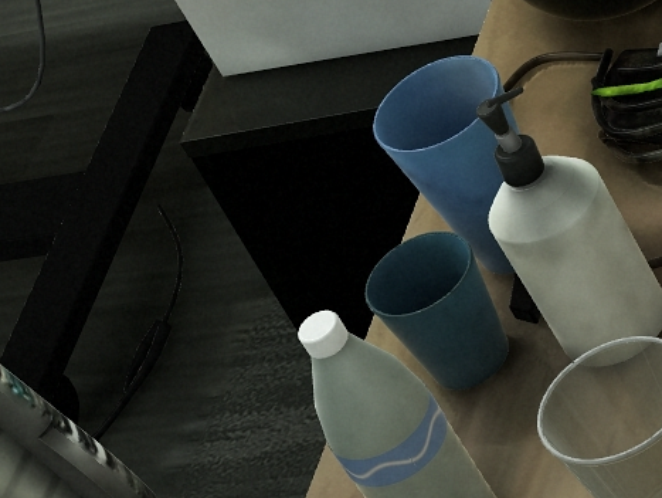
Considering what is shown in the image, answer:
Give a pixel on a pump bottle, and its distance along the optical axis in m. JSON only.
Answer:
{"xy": [567, 261], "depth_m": 1.870}

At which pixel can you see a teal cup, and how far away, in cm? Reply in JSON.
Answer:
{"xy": [425, 304], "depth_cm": 199.4}

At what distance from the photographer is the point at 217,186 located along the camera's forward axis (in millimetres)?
2788

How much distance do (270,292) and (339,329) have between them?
160.8cm

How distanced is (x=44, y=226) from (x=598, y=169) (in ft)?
4.806

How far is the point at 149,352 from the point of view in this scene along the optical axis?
3370mm

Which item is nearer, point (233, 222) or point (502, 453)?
point (502, 453)

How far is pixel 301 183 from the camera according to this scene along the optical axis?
2.831 metres

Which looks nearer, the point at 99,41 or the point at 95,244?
the point at 95,244

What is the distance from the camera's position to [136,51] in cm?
386.1

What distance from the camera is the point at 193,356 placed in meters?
3.354

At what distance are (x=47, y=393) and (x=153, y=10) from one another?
807mm

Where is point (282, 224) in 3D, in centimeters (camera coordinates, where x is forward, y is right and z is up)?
(280.0, -4.4, 2.2)

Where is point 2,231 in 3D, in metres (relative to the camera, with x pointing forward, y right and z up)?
(3.481, -0.373, 0.019)

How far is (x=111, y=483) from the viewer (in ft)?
6.198

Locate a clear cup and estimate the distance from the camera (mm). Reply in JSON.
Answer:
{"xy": [634, 444], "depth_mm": 1810}

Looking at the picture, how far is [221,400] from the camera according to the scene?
3.276 meters

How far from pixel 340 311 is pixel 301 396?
0.374 metres

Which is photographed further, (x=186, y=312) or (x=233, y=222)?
(x=186, y=312)

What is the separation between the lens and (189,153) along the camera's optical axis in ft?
9.078
